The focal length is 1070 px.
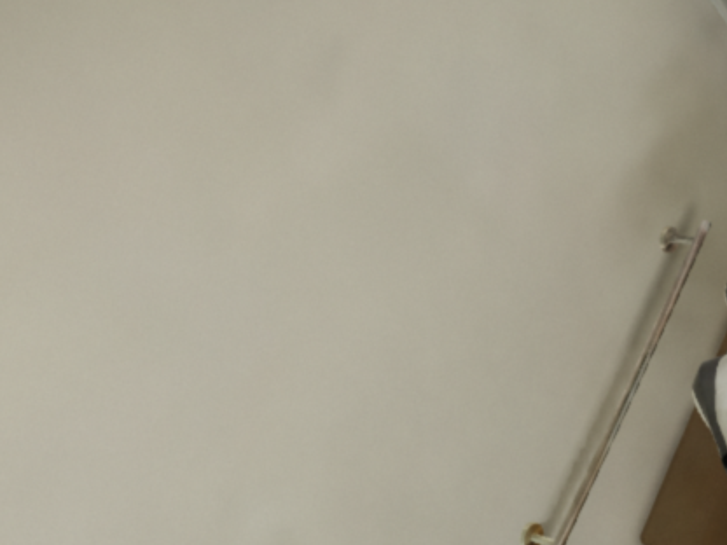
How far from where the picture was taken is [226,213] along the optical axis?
142.8cm

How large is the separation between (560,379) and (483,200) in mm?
354

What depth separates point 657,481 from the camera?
197.5 cm

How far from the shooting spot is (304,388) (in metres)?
1.508

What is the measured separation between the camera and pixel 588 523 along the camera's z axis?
73.41 inches

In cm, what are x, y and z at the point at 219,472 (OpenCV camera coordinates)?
(-18.4, 26.4, 143.8)

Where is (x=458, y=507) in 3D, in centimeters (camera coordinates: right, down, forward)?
(15.3, 37.4, 168.4)

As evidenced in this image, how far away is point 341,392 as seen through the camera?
1.544 meters

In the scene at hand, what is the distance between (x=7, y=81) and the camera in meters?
1.267

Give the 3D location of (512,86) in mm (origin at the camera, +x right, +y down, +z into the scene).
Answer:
(241, -296, 1709)

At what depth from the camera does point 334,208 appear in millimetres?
1524

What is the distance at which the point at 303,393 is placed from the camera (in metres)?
1.507

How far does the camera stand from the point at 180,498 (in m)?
1.408
